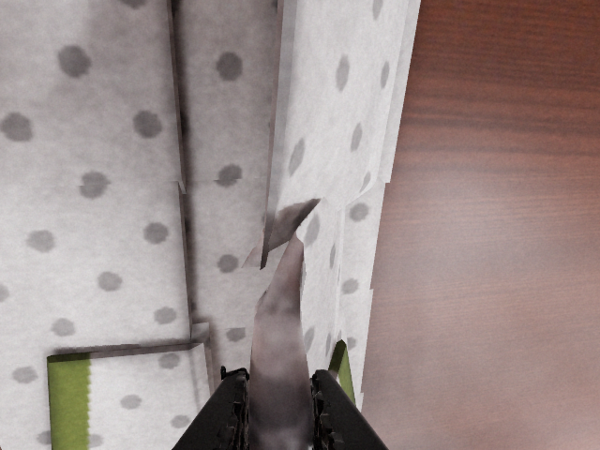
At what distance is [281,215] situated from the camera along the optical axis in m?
0.095

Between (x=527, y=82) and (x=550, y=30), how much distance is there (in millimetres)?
19

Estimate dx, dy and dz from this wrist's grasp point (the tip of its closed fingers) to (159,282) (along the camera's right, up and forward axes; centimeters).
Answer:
(-4.7, 1.8, 4.9)

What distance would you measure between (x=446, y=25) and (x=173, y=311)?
0.146 m

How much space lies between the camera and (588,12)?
0.158 m

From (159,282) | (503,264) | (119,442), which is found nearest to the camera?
(159,282)

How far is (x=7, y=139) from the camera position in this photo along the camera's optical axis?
4.25 inches

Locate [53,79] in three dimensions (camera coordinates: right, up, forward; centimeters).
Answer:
(-6.9, 4.1, 10.5)

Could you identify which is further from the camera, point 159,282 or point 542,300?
point 542,300

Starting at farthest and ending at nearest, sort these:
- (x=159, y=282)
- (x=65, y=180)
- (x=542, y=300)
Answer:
(x=542, y=300)
(x=159, y=282)
(x=65, y=180)

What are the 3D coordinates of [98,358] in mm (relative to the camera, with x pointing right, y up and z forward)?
(-76, -51, 143)

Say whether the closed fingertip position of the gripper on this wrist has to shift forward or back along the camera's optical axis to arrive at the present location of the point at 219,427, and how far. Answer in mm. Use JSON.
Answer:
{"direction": "back", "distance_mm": 29}

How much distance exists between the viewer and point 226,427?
65 millimetres

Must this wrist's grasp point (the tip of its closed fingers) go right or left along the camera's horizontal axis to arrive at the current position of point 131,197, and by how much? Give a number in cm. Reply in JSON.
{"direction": "left", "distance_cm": 5.1}

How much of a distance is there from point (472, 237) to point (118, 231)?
157 millimetres

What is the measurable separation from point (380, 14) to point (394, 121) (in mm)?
46

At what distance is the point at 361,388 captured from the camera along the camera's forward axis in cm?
21.6

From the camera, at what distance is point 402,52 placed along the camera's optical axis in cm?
13.8

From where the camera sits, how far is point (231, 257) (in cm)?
15.1

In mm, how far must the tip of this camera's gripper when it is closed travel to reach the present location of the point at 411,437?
198

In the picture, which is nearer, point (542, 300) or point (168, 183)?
point (168, 183)

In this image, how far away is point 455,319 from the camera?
0.699ft

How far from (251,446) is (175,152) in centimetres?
8.8

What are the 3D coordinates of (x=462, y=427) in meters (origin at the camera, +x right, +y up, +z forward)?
(0.106, -0.133, 0.262)

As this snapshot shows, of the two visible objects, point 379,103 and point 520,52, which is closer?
point 379,103

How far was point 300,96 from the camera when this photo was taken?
0.263 ft

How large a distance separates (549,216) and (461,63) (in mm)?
98
